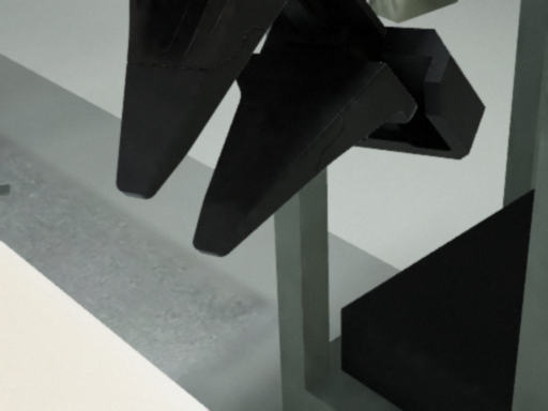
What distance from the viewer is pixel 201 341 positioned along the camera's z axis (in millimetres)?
1573

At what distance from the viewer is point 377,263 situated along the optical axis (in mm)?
1719

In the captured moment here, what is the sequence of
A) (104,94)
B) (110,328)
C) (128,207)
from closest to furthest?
1. (110,328)
2. (128,207)
3. (104,94)

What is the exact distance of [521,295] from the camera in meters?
1.22

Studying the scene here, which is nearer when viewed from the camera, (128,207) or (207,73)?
(207,73)

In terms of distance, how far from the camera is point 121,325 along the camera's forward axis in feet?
5.28

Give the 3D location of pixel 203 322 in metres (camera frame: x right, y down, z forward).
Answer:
(-0.102, 0.170, 1.609)

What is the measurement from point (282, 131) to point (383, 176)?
1.62 m

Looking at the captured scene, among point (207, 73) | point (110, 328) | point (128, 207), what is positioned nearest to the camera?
point (207, 73)

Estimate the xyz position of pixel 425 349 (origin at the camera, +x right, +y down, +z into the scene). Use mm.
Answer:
(157, 149, 1150)

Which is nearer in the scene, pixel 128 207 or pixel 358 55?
pixel 358 55

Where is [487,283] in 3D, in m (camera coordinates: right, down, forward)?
(0.239, 0.087, 1.241)

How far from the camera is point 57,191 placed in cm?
192.7

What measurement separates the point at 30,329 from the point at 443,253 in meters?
1.12

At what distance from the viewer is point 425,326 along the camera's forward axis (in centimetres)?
118.0

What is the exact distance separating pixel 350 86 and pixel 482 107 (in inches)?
2.76

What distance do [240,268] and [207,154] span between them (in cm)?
36.0

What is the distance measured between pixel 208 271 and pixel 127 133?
1431 mm

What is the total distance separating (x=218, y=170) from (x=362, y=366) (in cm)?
92.3

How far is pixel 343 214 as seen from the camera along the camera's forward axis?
1839mm

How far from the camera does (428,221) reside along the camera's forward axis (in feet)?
5.96

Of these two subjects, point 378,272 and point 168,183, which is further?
point 168,183

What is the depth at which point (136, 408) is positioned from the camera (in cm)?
18.4
